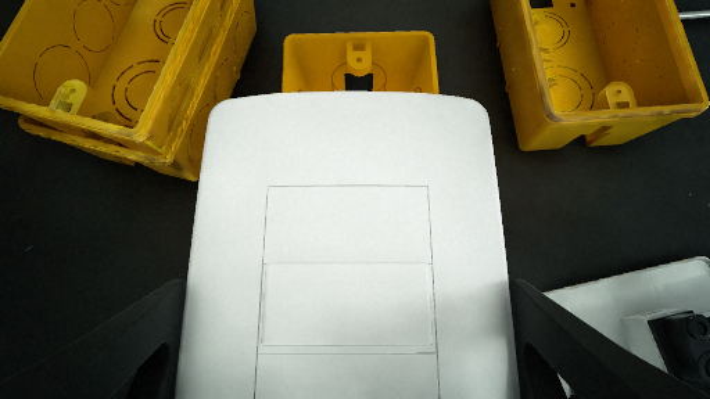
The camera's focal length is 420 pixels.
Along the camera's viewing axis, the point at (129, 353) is 3.1 in out.
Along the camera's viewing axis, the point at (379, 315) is 3.8 in out.
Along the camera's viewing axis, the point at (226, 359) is 3.8 in out.
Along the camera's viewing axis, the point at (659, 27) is 7.5 in out.
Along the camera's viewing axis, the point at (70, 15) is 7.1 in out.
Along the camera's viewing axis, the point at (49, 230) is 8.1 in out.
